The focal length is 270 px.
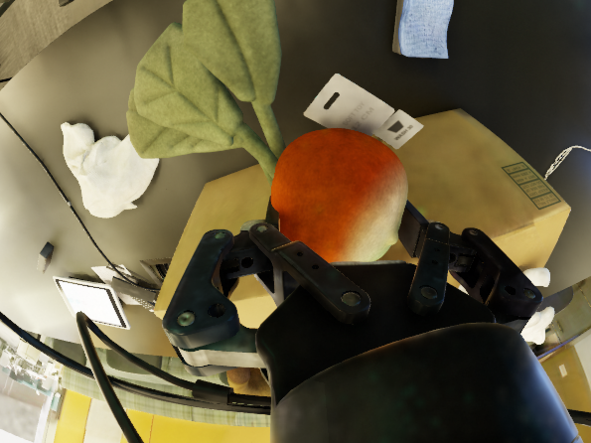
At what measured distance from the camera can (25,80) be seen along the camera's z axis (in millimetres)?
277

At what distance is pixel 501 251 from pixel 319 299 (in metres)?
0.09

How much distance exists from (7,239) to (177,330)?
3.601 ft

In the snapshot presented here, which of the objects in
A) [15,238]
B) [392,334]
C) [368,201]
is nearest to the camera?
[392,334]

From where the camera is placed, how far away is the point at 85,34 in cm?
25.9

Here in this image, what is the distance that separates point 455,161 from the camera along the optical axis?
0.28 metres

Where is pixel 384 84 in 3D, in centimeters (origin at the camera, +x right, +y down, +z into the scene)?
(13.2, -20.2, 35.1)

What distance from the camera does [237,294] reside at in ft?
0.81

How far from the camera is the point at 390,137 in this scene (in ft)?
0.51

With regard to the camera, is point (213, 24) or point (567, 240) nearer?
point (213, 24)

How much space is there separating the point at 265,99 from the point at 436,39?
28.8cm

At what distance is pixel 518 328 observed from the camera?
0.08m

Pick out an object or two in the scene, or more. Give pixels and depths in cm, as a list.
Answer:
- white cloth [103, 192]: 39.1 cm
- plush radish [186, 95]: 13.1 cm
- tablet [90, 300]: 67.1 cm
- blue sponge [436, 2]: 22.2 cm
- small dark block [45, 256]: 53.4 cm

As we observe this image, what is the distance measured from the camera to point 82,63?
0.29 meters

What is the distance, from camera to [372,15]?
0.923ft

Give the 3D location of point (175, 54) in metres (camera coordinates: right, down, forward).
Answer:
(-0.064, -0.088, 0.114)

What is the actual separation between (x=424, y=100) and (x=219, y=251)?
40.4 cm

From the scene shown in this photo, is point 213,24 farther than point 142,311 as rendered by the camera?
No
